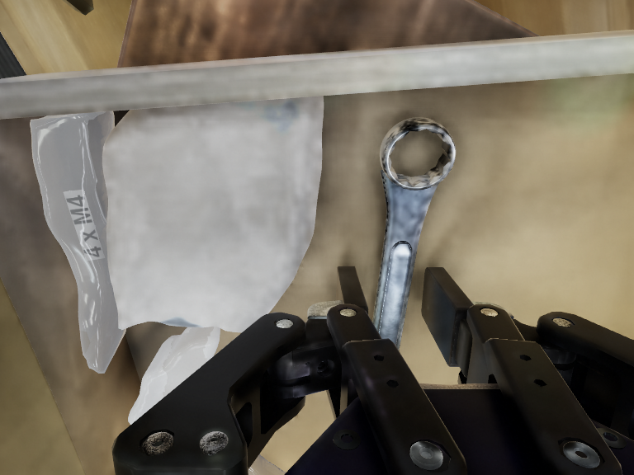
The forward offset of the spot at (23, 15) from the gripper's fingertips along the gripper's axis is 142 mm.
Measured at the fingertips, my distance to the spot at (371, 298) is 10 mm.
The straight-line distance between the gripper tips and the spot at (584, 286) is 83 mm.
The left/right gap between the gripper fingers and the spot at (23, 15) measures 209 mm left.
